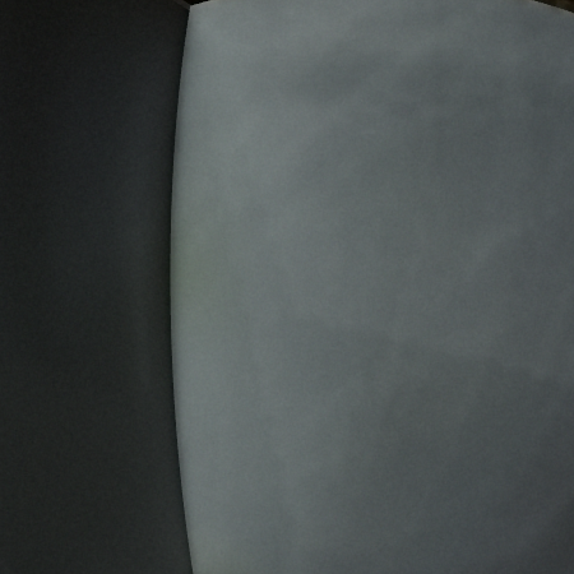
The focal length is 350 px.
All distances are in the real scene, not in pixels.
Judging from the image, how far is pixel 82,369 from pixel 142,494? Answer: Pixel 82,369 and pixel 142,494 sit about 16.6 cm from each other.
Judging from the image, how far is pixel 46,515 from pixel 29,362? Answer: Pixel 46,515 and pixel 29,362 sit about 12.5 cm from each other.
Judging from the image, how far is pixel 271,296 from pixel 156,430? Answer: Pixel 271,296 and pixel 156,430 sit about 17.7 cm from each other.
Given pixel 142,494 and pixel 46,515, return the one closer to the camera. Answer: Between pixel 46,515 and pixel 142,494, the nearer to the camera turns out to be pixel 46,515.
